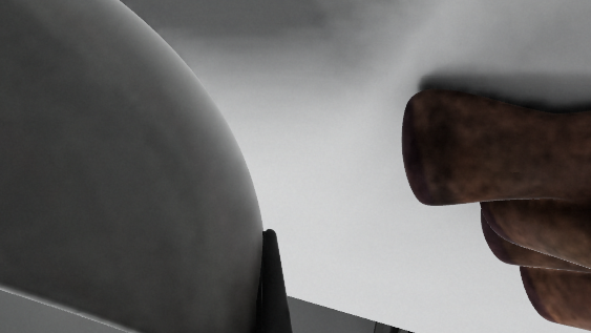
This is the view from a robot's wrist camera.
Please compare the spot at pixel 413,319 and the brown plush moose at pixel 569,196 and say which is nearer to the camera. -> The brown plush moose at pixel 569,196
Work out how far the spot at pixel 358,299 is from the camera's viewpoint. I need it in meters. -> 0.532 meters
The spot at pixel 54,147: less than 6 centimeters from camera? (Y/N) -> N
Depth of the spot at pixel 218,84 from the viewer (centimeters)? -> 23.6 centimeters
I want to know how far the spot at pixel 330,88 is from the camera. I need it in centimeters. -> 21.6 centimeters
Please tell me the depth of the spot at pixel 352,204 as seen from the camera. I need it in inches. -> 12.5 inches
